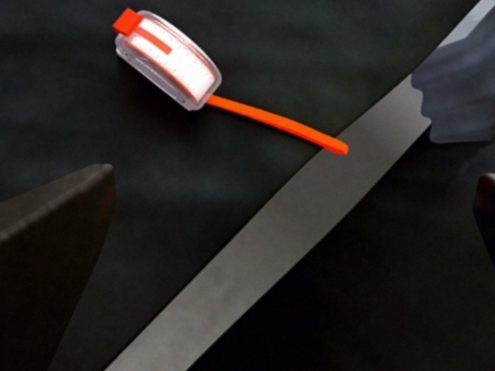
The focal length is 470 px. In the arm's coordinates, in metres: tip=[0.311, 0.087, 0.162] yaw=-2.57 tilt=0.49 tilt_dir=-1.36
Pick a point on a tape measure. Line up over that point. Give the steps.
Tape measure: at (149, 44)
Going straight down, the gripper lands at: (218, 170)
Gap right in the picture ≈ -0.043 m
Gap up in the picture ≈ 0.064 m
Picture right, in the arm's axes = (cos(yaw), sin(yaw)) = (cos(-2.57), sin(-2.57)) = (-0.841, -0.541)
Picture up, in the arm's axes = (-sin(yaw), cos(yaw)) = (0.541, -0.841)
Move = gap right × picture right + gap up × picture up = -0.043 × (-0.841, -0.541) + 0.064 × (0.541, -0.841) = (0.071, -0.031) m
New position = tip + move = (0.311, 0.087) + (0.071, -0.031) = (0.382, 0.056) m
Length of the move = √(0.071² + (-0.031)²) = 0.077 m
Lined up before moving (within 0.02 m)? 0.077 ≥ 0.02, so no
